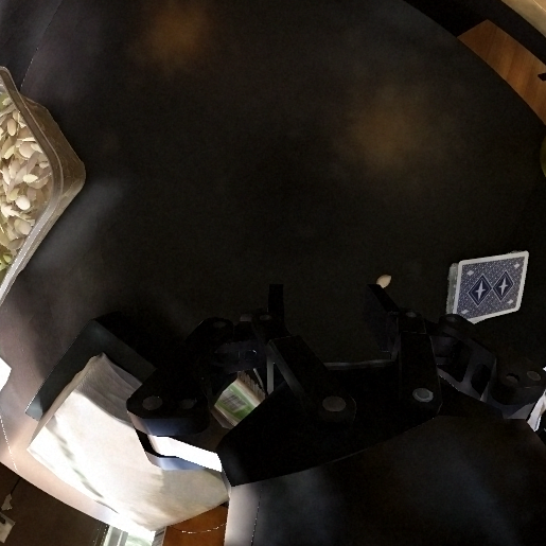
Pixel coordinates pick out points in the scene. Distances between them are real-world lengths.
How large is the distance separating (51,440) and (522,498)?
32.6 cm

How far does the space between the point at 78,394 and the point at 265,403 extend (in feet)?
0.588

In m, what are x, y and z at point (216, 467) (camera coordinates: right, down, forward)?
(-0.016, 0.054, 0.072)

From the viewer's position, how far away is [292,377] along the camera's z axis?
83mm

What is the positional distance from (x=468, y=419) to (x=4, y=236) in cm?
28.9

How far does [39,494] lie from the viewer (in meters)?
0.681

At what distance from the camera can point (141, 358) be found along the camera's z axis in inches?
8.86

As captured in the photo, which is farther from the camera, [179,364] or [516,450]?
[179,364]

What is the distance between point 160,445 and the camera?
0.074 meters

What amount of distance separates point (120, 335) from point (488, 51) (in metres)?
1.382

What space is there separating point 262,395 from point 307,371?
0.209 m

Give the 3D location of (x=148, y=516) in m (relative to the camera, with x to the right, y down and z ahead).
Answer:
(-0.136, 0.263, 0.235)

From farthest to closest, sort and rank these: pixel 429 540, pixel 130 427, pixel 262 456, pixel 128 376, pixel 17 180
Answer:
pixel 128 376
pixel 130 427
pixel 17 180
pixel 262 456
pixel 429 540

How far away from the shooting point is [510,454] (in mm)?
31

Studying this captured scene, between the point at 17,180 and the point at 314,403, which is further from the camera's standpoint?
the point at 17,180

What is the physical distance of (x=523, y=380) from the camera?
73 mm

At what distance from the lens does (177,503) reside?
0.225m

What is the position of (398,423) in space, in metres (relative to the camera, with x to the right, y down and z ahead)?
(0.033, 0.041, 0.070)

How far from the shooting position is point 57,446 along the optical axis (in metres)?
0.203

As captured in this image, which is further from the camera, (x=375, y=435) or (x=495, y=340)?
(x=495, y=340)

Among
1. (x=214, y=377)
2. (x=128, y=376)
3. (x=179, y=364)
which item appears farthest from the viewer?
(x=128, y=376)

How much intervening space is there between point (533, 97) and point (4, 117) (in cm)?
154.6

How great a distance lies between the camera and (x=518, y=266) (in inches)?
8.74
